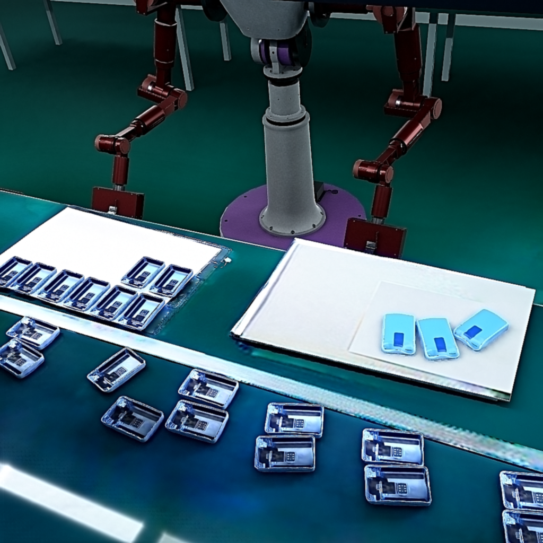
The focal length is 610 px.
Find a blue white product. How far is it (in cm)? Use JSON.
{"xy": [112, 379], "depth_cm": 119.4}
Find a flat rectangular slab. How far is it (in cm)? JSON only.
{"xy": [305, 290], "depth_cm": 132.7}
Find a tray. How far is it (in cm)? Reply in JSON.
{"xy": [194, 281], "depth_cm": 140.5}
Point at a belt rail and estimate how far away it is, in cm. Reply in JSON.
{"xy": [417, 424], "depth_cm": 105.9}
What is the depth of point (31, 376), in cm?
122.1
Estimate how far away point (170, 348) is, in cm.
124.6
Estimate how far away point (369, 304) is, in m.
1.277
